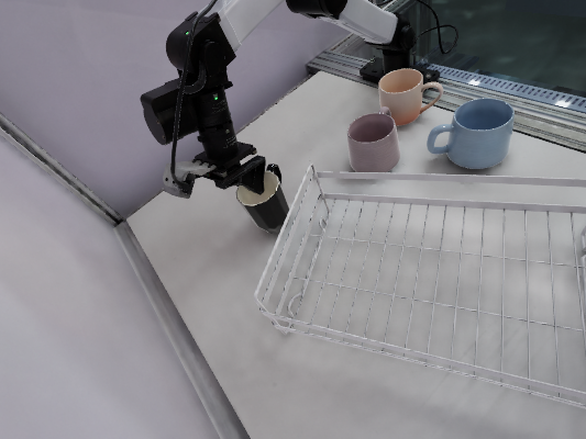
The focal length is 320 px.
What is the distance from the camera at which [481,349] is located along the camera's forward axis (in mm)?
446

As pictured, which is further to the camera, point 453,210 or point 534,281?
point 453,210

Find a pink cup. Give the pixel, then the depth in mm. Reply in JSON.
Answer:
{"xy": [391, 86], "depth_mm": 747}

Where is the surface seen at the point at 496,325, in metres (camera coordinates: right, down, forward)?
(0.279, 0.146, 0.458)

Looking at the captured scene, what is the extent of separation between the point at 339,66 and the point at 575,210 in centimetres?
71.3

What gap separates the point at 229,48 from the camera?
1.468 feet

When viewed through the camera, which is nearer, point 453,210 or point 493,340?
point 493,340

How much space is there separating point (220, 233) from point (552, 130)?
0.674 m

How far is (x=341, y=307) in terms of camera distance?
534 mm

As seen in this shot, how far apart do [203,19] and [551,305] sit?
605mm

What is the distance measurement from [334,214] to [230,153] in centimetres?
24.5

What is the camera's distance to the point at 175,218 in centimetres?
78.1

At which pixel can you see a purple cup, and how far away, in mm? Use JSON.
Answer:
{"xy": [376, 128], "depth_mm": 695}

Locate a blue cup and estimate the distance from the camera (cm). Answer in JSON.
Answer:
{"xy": [472, 139], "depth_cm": 57.3}

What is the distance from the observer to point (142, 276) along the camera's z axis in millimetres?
723

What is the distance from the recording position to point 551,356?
16.60 inches

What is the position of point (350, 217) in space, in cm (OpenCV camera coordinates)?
(11.0, -0.3, 63.5)

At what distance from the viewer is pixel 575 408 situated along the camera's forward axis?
0.387 meters

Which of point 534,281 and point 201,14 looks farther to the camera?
point 534,281

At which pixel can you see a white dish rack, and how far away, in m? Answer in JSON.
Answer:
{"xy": [423, 201], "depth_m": 0.545}

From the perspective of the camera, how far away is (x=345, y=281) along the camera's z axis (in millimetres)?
559
